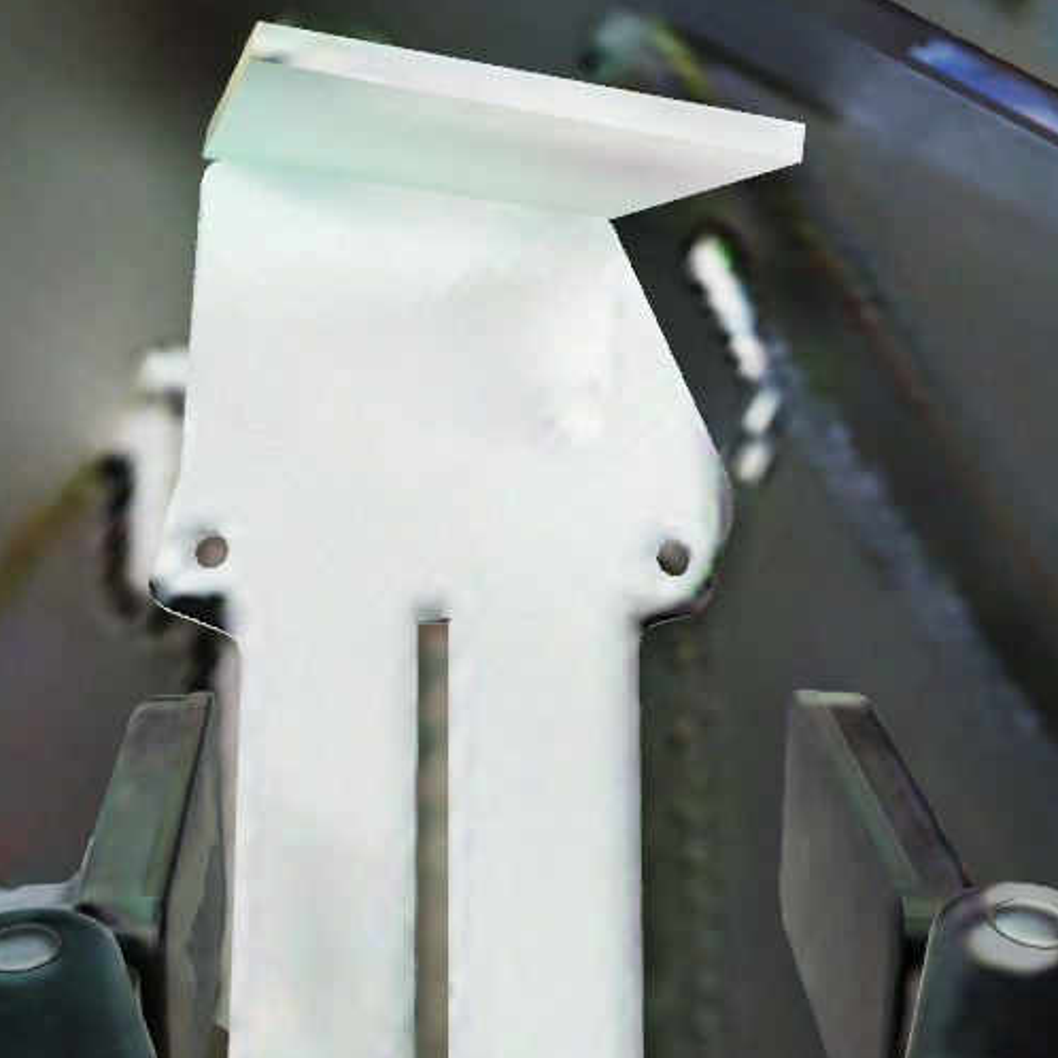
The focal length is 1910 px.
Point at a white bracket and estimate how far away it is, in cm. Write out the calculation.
Location: (411, 374)
Edges: (161, 529), (679, 619)
Apparent size = sqrt((679 - 161)^2 + (619 - 529)^2) = 526 px
Real size: about 5.7 cm
Distance from the camera = focal length * real size / apparent size = 1910 * 5.7 / 526 = 20.7 cm
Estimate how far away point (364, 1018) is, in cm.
19.3
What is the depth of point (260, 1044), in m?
0.19
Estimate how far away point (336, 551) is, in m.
0.21
